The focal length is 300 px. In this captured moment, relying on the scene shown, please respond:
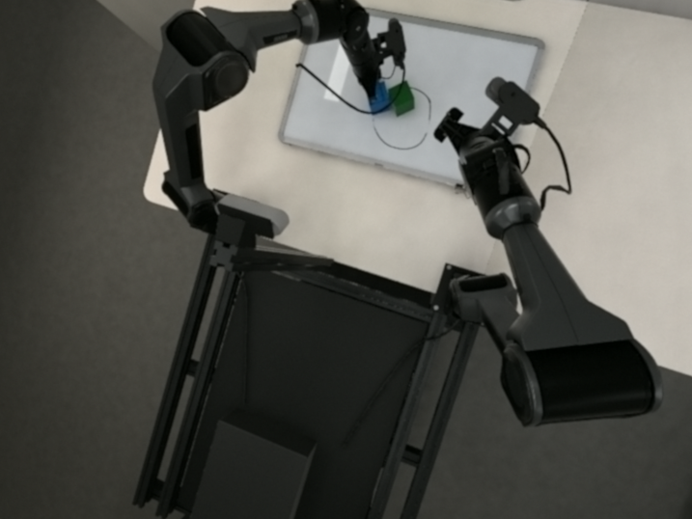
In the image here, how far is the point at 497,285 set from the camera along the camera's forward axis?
1.564 ft

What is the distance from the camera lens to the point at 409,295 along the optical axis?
1.27m

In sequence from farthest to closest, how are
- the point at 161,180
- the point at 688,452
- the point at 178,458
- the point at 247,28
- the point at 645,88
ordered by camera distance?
the point at 688,452
the point at 161,180
the point at 178,458
the point at 645,88
the point at 247,28

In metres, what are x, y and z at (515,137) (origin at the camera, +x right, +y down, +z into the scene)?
(0.400, -0.284, 0.680)

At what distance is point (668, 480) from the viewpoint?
116.1 cm

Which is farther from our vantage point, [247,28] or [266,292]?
[266,292]

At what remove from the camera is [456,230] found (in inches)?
28.34

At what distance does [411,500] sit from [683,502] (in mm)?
1492

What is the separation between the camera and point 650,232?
0.62m

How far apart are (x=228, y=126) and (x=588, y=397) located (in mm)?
958

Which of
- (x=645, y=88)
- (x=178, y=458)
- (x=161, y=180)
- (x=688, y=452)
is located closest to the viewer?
(x=645, y=88)

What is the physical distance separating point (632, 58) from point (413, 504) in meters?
1.13

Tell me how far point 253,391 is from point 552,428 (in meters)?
1.36

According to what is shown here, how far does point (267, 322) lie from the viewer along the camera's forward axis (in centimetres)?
78.3

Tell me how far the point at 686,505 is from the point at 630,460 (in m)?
0.28

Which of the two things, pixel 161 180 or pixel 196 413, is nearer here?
pixel 196 413

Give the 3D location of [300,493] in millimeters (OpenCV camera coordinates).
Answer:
(-106, 574, 733)

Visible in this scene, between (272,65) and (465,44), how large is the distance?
0.50 meters

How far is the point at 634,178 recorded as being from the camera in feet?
2.06

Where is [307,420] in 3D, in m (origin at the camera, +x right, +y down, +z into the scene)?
(-0.091, 0.401, 0.750)

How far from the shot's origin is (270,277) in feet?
2.58

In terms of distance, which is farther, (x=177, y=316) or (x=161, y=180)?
(x=177, y=316)

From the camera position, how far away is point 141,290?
1.83 m
